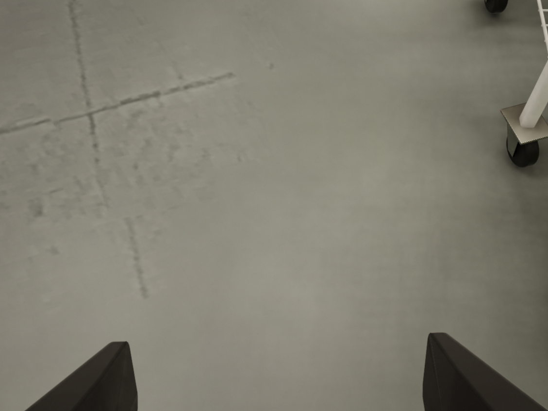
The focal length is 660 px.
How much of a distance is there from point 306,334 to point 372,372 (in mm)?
77

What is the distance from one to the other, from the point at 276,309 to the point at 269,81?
31.2cm

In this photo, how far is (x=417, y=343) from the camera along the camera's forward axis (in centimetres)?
68.0

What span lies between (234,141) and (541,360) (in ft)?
1.38

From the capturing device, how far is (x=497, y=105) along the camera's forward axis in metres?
0.83

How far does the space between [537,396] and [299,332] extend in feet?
0.80

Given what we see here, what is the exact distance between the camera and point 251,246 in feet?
2.42

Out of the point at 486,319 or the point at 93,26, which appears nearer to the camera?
the point at 486,319

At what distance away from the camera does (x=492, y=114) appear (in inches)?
32.36

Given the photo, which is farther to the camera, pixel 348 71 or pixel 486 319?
pixel 348 71

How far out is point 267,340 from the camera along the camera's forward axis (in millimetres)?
684

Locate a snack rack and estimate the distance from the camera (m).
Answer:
[525,140], 0.731 m

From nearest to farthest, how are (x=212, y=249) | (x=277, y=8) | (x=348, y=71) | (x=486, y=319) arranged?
1. (x=486, y=319)
2. (x=212, y=249)
3. (x=348, y=71)
4. (x=277, y=8)

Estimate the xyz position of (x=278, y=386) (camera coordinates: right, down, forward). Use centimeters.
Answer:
(0.5, 18.1, 66.1)

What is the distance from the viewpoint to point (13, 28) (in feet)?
2.98

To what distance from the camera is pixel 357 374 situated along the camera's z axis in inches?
26.18

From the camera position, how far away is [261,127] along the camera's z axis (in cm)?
81.9

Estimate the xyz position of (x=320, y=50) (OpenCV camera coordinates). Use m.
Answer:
(0.061, -0.206, 0.879)
